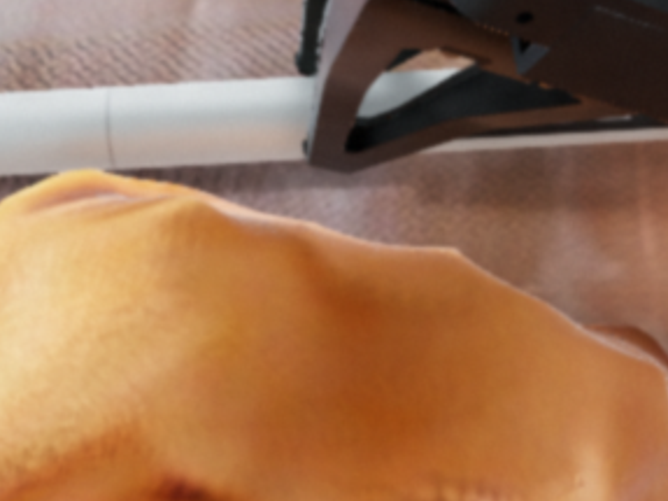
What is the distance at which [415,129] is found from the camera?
235mm

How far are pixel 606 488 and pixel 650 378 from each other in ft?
0.063

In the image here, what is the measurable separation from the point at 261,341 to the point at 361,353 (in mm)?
16

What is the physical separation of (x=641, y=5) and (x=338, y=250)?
64 millimetres

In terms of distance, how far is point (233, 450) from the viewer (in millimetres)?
177

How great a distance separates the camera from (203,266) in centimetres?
18.4

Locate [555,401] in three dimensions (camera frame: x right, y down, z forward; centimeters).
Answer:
(3.3, 2.3, 17.6)

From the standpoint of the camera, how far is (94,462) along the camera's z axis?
0.593ft

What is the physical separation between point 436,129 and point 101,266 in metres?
0.080

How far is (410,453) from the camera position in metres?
0.174

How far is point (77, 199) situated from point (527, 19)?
9.1 centimetres

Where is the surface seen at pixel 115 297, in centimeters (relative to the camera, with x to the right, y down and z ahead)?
(-3.5, 0.7, 18.3)

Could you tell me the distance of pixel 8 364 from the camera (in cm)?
18.6

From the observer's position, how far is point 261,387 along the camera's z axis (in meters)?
0.180

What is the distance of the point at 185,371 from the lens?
18.1 centimetres

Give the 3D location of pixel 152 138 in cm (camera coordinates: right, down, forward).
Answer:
(-4.0, -2.4, 24.9)

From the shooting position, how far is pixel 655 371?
184 mm
